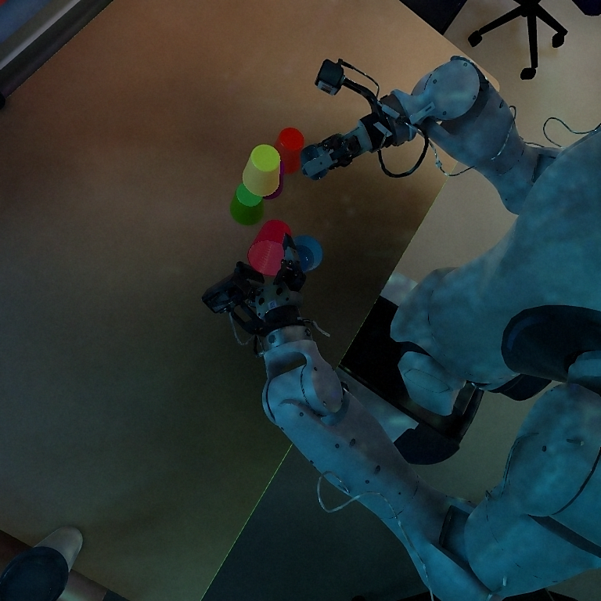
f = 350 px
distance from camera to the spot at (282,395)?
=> About 48.0 centimeters.
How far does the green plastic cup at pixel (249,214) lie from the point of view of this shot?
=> About 74.3 centimeters.
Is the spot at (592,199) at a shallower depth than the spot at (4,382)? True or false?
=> True.
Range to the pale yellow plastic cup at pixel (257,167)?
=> About 64.2 centimeters.
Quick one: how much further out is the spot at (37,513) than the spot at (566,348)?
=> About 29.6 centimeters.
